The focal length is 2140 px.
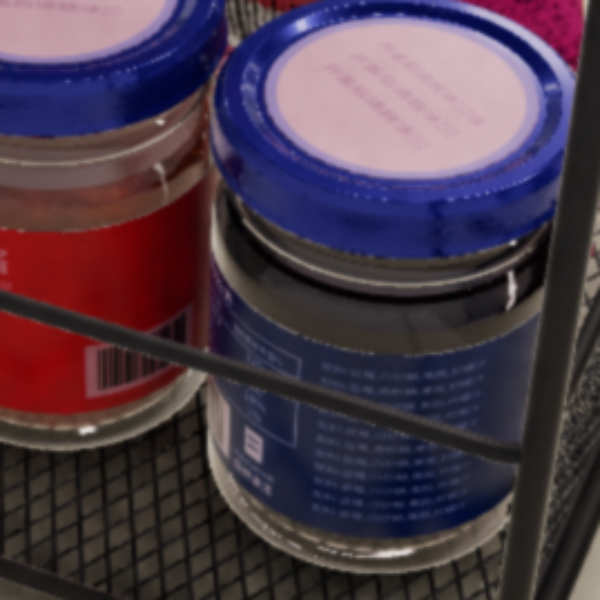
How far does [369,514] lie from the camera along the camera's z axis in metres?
0.356

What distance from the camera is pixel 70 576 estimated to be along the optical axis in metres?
0.368

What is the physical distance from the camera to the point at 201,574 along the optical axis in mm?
370

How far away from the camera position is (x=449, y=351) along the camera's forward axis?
0.334 m

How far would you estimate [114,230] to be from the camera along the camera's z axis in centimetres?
35.4

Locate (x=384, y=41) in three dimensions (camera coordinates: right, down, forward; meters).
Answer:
(0.014, -0.042, 0.346)

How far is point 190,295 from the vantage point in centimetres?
37.7

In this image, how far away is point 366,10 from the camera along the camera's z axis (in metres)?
0.352

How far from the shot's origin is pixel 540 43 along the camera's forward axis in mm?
346

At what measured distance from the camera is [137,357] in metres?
0.375
